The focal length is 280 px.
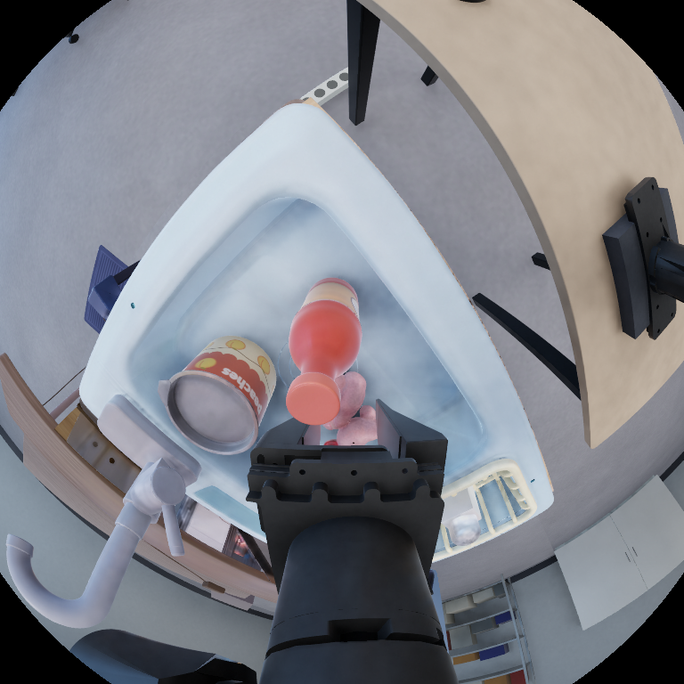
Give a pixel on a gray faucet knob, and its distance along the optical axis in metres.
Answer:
(166, 491), 0.128 metres

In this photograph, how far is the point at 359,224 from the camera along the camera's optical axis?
11.2cm

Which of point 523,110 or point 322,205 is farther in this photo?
point 523,110

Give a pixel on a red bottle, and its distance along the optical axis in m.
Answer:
(310, 339), 0.107 m

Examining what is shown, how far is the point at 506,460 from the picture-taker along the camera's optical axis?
0.545 feet

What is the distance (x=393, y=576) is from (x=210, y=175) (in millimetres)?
170

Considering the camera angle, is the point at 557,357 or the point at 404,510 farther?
the point at 557,357

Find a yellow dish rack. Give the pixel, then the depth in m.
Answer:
(508,464), 0.163 m

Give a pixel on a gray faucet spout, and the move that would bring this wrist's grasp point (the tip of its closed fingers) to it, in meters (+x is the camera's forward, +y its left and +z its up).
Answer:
(125, 525), offset (-0.079, 0.145, -0.072)

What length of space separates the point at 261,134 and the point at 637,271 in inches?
14.51

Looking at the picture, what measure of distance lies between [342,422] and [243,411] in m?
0.075

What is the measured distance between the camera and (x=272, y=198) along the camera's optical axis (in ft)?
0.368

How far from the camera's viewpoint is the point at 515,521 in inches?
8.07

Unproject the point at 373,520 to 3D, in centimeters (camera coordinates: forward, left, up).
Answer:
(9.5, -1.2, -7.0)

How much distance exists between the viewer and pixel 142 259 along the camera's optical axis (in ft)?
0.391

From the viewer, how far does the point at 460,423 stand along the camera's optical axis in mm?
200

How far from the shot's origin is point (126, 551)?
0.106 meters

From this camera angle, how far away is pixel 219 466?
0.609 feet

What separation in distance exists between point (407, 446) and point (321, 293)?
3.33 inches

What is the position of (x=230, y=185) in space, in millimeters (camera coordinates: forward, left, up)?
(106, 49, 69)

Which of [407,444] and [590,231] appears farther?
[590,231]
